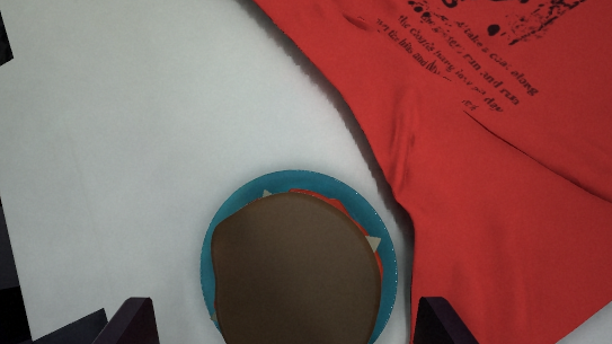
Does the camera see the burger patty at pixel (277, 243) at a greater distance than the spot at pixel (336, 183)? no
If I'm looking through this camera, how far away is the spot at pixel (299, 273)? 10.9 cm
What's the depth of the spot at pixel (1, 56) in this frame? 20.1 cm
how far between the burger patty at pixel (277, 243) and the spot at pixel (336, 183) 5.6 cm
From where this photo was taken, how far away is the spot at pixel (5, 124)? 19.0 cm
ok so the spot at pixel (2, 258) and the spot at pixel (467, 214), which one is further away from the camera in this shot the spot at pixel (2, 258)
Between the spot at pixel (2, 258) and the spot at pixel (299, 273), how far is it? 145.7 cm
Guess how far the spot at pixel (242, 18) is from the lens. 19.0 cm
